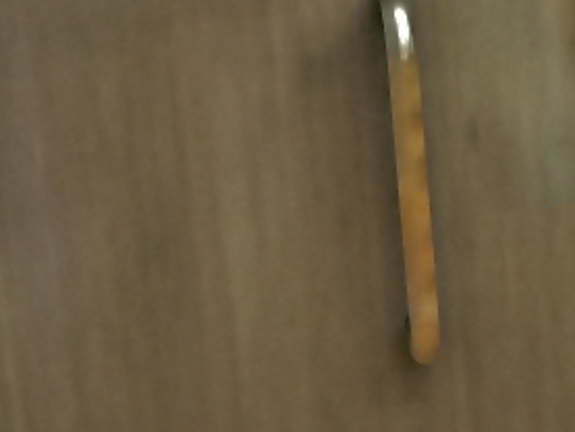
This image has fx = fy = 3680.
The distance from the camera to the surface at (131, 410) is 1040mm.
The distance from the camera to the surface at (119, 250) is 1020mm.
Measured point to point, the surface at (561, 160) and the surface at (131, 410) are 141mm apart.
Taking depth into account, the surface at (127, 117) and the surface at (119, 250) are 40mm apart.
